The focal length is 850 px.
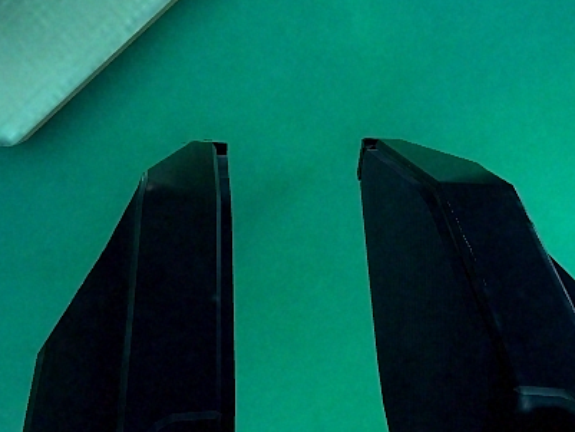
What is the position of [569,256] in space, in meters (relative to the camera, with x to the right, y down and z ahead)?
(0.049, 0.007, 0.154)

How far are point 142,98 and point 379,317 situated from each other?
0.217 ft

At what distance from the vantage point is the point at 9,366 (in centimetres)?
14.8

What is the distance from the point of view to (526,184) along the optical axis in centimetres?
15.1

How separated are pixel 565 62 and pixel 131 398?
0.375 feet

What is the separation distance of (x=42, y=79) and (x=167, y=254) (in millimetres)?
74

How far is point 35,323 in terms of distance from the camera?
0.147 m

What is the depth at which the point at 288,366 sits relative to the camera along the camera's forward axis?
153mm

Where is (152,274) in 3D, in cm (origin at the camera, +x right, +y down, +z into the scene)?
(-1.1, 0.5, 6.8)

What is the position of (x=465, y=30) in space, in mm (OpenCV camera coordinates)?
(29, -30, 146)

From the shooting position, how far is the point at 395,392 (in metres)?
0.088

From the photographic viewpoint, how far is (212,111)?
0.145m

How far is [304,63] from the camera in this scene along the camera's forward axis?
14.5cm

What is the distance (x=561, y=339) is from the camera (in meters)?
0.063

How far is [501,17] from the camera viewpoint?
147mm

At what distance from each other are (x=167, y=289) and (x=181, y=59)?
0.083 m
